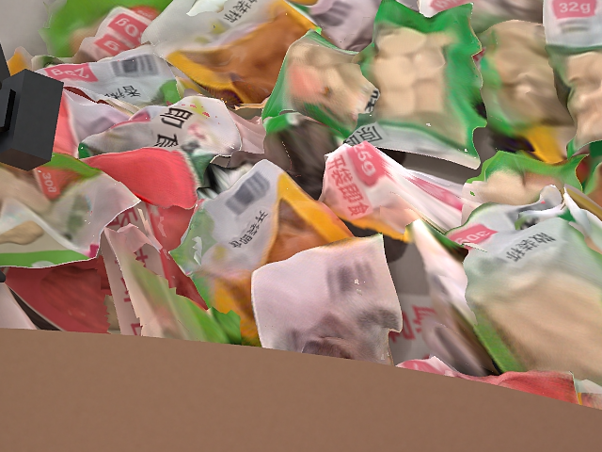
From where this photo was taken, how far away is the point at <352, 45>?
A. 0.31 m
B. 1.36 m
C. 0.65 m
B.
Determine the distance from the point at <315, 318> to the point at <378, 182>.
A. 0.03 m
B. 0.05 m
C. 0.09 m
C.
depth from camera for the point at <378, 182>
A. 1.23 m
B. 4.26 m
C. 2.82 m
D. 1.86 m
A.
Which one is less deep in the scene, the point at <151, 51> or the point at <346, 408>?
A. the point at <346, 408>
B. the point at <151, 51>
A.
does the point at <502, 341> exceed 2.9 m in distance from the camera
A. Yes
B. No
B.
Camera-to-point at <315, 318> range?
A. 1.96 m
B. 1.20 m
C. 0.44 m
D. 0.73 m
B.
